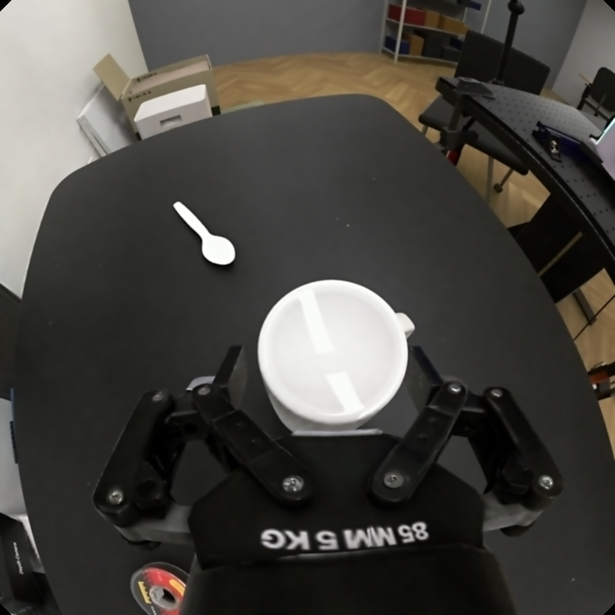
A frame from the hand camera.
In the wrist camera image, what side-to-side and up-down translation aligns the tool tip with the white plastic spoon at (219, 253) in millimeters?
Move 105 mm left and 26 mm up to align with the white plastic spoon at (219, 253).
Tell me the end-effector-frame translation to the point at (35, 273). I need it in millimeters.
Move 418 mm left, 19 mm up and 159 mm forward.
The point at (68, 301) is to the right of the end effector, true? Yes or no?
No
For the fingertips to meet the point at (337, 275), what sideways, vertical and forward/back shift is required in millimeters?
Shift 21 mm right, 5 mm up and 142 mm forward.
How far to go forward till I'm level with the point at (68, 301) in millimeters?
Approximately 123 mm.
